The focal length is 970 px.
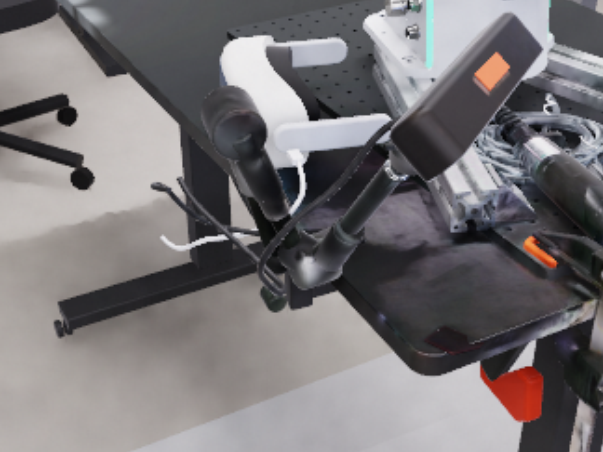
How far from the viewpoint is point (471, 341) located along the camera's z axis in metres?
0.728

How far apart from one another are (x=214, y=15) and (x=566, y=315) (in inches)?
28.30

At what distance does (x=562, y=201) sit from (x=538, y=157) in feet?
0.196

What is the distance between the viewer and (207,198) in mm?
1892

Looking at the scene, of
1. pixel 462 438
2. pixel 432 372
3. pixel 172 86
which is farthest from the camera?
pixel 462 438

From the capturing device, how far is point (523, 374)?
88.3 cm

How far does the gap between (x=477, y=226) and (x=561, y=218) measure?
0.249 feet

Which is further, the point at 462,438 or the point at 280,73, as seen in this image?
the point at 462,438

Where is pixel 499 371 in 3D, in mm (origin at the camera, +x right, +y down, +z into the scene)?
(185, 136, 910)

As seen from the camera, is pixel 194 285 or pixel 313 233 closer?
pixel 313 233

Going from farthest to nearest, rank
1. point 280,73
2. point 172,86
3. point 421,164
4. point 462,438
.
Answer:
1. point 462,438
2. point 172,86
3. point 280,73
4. point 421,164

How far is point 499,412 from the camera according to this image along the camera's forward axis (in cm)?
171.5

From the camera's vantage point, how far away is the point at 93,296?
1.896 meters

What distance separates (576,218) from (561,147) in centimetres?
12.5

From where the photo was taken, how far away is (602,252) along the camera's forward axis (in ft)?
2.455

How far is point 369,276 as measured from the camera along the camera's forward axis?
79.8 centimetres

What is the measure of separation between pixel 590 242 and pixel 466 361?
0.137 m

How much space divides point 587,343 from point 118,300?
48.71 inches

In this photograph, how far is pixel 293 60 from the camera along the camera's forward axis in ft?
3.465

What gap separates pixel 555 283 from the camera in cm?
78.8

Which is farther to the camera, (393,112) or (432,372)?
(393,112)

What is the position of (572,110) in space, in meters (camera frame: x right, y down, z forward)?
(0.285, -0.121, 1.028)

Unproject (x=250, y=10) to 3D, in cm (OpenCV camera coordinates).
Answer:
(-7.0, -29.3, 131.6)
